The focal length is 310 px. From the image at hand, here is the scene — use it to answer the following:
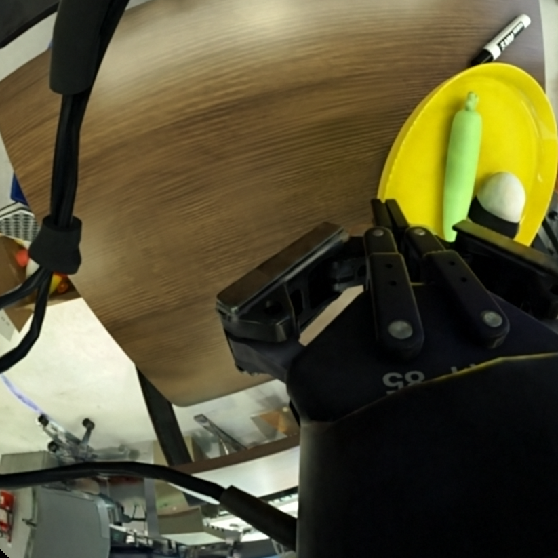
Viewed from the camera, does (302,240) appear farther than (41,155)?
No

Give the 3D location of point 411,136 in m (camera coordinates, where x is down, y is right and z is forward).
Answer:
(-0.078, 0.073, 0.149)

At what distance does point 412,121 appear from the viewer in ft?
0.418

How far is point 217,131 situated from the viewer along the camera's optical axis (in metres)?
0.234

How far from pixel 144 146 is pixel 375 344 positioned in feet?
0.785

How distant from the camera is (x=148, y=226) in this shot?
0.268 m

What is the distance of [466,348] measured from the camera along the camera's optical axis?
7.0cm

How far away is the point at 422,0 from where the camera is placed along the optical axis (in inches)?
7.28

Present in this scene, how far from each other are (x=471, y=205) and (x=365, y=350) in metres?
0.164

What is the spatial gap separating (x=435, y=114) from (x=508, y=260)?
10.2 centimetres

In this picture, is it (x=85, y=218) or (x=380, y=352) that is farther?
(x=85, y=218)

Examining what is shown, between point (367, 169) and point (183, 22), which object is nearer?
point (183, 22)

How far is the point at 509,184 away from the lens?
153 millimetres

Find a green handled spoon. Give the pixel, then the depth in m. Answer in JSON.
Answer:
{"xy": [463, 118], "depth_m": 0.134}

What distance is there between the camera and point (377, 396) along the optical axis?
65mm

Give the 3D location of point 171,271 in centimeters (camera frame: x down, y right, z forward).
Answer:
(-0.5, -10.7, 29.8)

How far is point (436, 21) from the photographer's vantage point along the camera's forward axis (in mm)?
198

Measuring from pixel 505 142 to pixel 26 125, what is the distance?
38.8cm
